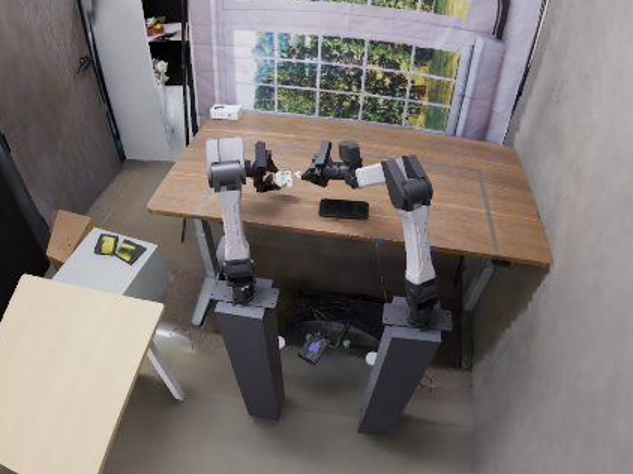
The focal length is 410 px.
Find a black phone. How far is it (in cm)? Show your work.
Position in the image: (341, 209)
Edges: (319, 207), (368, 211)
Apparent size = √((368 − 319)² + (211 − 207)²) = 49 px
Actual size ≈ 16.9 cm
Distance = focal length × actual size ÷ apparent size = 410 × 16.9 ÷ 49 = 141.4 cm
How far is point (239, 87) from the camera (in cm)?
186.4
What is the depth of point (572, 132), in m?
1.210
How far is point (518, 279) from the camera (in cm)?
157.1
